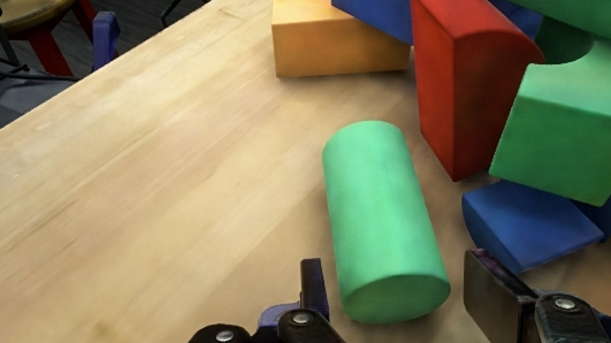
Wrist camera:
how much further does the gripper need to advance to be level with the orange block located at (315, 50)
Roughly 0.123 meters
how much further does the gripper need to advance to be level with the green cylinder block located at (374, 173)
Roughly 0.022 meters
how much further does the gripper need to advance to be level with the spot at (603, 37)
Roughly 0.014 meters
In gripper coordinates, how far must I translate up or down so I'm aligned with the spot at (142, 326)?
Down by 0.028 meters
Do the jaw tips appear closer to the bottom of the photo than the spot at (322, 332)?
No
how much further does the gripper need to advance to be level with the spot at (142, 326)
Roughly 0.011 meters
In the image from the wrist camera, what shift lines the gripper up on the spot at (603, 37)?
Right by 0.067 meters and up by 0.079 meters
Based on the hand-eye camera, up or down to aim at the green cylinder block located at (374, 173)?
Up
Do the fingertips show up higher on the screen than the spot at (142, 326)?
Yes
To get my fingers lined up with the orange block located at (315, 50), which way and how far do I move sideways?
Left by 0.021 meters
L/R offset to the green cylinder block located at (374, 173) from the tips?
Left by 0.004 meters
